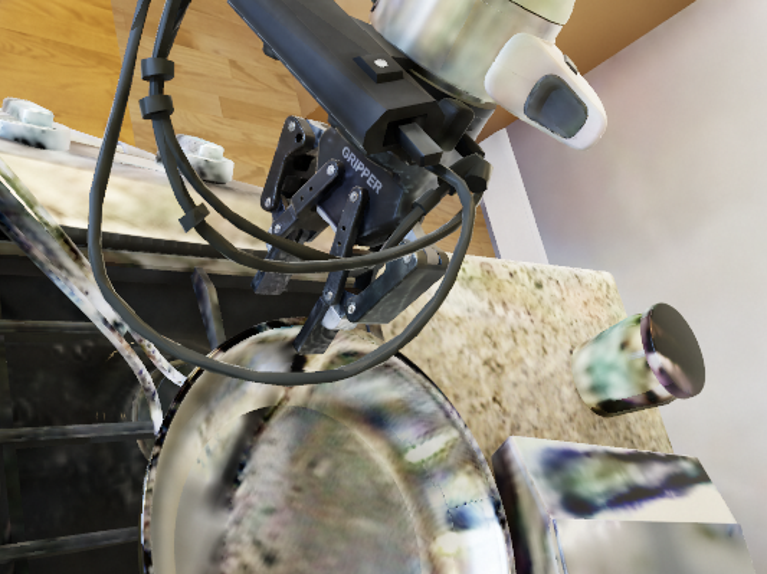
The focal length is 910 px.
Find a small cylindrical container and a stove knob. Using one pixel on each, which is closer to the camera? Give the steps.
Small cylindrical container: at (662, 366), depth ≈ 79.7 cm
Stove knob: at (12, 118), depth ≈ 55.8 cm
Compare the depths: 55.8 < 79.7
Closer to the camera: stove knob
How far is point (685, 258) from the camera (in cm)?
210.9
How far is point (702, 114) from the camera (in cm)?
209.7
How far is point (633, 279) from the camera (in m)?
2.20
